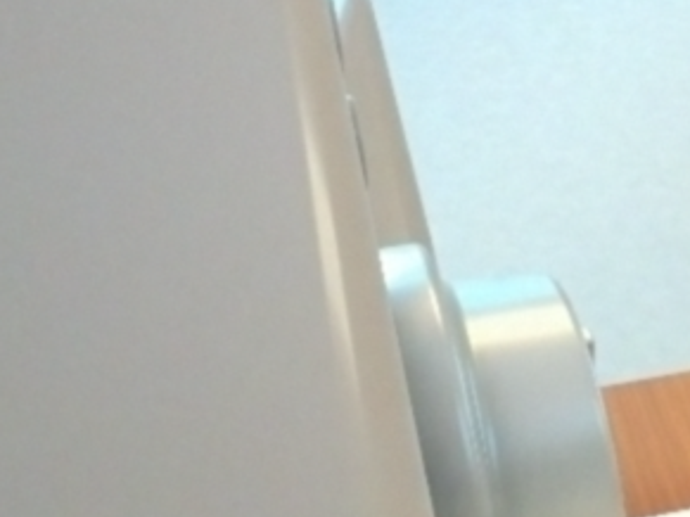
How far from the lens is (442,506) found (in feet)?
0.376

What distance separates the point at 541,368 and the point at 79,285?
0.052 m

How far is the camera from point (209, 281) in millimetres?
84

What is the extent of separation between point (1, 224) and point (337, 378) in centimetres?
2.7

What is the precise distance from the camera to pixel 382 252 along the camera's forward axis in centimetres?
13.5

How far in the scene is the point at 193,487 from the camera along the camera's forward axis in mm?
72

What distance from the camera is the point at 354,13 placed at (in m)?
0.295

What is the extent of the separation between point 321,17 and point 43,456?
47 millimetres

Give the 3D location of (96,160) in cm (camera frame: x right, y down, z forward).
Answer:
(-1.7, -0.7, 9.5)

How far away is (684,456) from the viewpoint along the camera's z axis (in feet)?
2.202

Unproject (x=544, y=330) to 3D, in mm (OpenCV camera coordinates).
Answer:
(19, 7, 126)

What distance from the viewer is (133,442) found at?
7.5cm

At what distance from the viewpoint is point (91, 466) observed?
2.91 inches

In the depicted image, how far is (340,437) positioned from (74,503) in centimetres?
1.4

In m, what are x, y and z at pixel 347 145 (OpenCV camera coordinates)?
(0.000, -0.008, 0.095)

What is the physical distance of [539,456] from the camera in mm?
120
